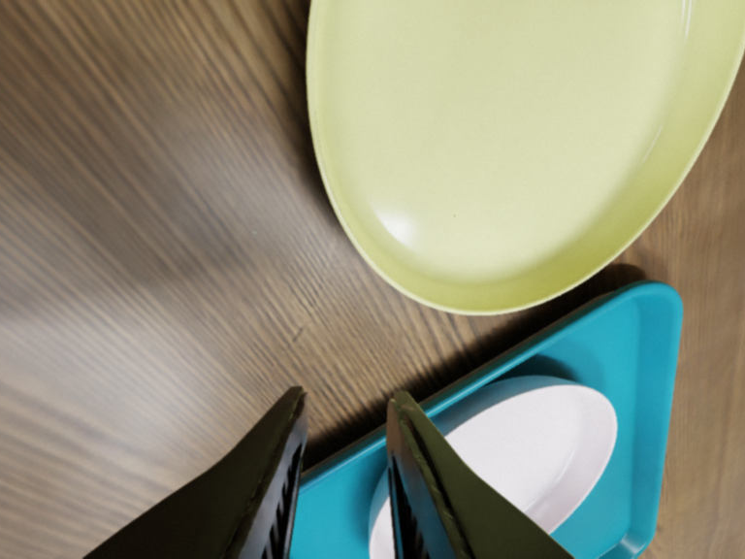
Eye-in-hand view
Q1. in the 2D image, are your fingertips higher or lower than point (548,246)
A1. lower

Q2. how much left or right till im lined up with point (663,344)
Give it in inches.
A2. right 8.1 in

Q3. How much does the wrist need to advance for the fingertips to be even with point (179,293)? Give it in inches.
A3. 2.0 in

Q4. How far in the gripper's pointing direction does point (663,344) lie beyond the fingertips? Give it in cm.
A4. 13.3 cm

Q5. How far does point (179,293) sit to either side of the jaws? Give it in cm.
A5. left 6.6 cm

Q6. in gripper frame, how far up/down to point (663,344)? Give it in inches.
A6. down 2.7 in

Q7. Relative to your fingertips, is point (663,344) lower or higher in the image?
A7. higher

